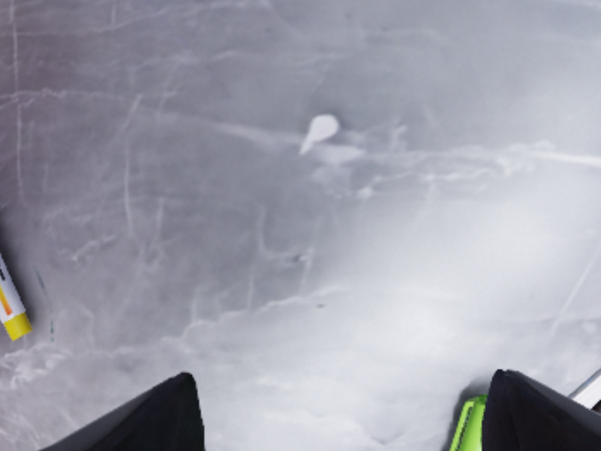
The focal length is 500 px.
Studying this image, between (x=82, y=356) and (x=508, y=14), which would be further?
(x=82, y=356)

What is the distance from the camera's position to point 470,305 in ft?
0.493

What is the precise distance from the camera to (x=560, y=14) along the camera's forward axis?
137 mm

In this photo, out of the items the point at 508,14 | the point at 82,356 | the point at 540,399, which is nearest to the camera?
the point at 540,399

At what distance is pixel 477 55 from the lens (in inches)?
5.57

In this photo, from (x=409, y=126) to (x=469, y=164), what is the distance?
2.1cm

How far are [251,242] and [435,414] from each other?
84mm

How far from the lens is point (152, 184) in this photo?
154 mm

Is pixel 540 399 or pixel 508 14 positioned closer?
pixel 540 399

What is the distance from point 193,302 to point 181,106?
0.062m

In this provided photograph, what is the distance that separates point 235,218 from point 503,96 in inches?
3.56

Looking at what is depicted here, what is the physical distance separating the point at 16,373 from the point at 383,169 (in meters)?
0.154

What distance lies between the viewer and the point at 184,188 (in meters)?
0.153

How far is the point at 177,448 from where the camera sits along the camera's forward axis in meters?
0.064

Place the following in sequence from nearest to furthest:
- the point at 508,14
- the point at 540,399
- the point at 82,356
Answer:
the point at 540,399 → the point at 508,14 → the point at 82,356

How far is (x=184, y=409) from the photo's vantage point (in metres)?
0.068

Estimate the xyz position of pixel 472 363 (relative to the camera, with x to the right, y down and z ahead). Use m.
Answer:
(0.056, 0.044, 0.152)

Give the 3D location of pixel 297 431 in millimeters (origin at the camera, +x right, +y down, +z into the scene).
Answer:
(-2, 70, 160)

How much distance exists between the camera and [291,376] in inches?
6.20

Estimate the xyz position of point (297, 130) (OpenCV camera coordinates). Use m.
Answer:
(-0.001, -0.029, 0.148)

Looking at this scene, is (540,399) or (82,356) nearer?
(540,399)

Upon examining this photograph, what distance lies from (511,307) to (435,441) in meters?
0.054

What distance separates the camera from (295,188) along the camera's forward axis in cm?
15.0
